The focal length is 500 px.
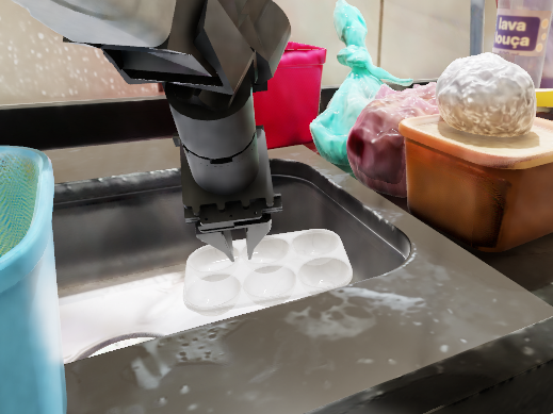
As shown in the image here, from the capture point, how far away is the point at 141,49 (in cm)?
29.0

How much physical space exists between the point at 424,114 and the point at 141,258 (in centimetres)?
35.8

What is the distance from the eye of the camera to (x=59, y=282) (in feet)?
1.89

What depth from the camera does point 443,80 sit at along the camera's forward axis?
40.1 centimetres

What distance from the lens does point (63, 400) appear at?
23.3 centimetres

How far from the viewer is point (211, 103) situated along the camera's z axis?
336 mm

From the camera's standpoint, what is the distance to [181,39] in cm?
27.3

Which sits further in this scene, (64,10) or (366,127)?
(366,127)

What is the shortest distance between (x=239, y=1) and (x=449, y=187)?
0.21 m

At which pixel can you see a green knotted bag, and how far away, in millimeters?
[347,23], 644 millimeters

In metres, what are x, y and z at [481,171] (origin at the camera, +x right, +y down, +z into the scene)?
(0.150, -0.026, 0.343)

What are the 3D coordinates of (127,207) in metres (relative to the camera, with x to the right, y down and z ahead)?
(-0.159, -0.001, 0.579)

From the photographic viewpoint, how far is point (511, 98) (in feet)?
1.18

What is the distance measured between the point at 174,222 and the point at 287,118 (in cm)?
18.5

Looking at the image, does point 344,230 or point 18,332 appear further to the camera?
point 344,230

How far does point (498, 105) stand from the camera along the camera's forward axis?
36.4 centimetres

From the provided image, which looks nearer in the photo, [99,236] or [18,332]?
[18,332]

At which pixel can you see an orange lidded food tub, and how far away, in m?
(472, 212), 0.363 m

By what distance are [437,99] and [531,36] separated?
8.28 inches
